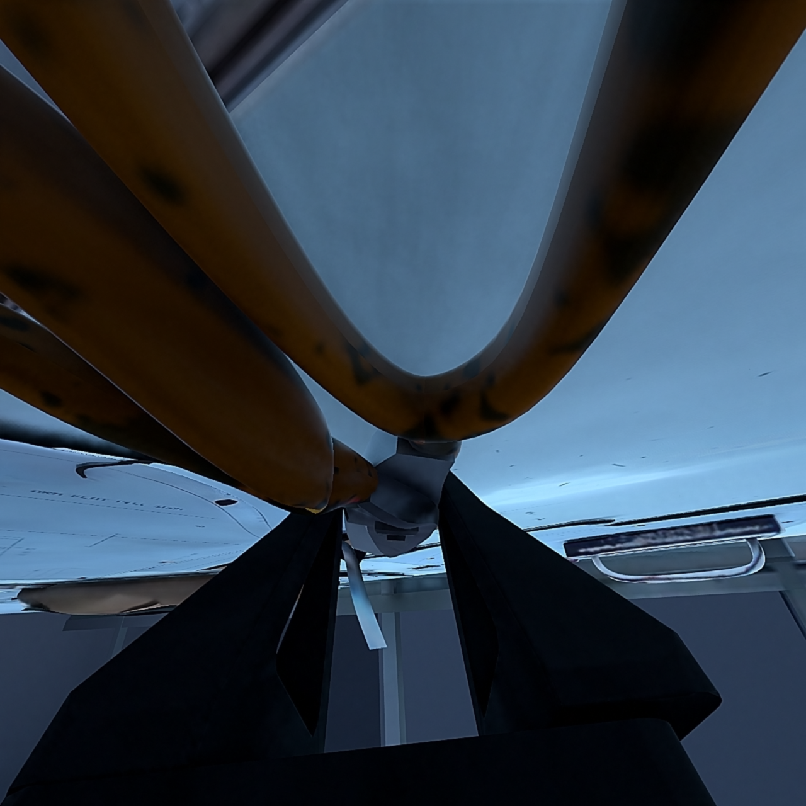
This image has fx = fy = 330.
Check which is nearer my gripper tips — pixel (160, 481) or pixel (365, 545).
pixel (365, 545)
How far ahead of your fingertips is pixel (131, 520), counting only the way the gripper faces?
~0.092 meters
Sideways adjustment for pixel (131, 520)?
left: 0.189 meters
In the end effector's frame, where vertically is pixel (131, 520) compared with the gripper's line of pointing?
down: 0.116 meters
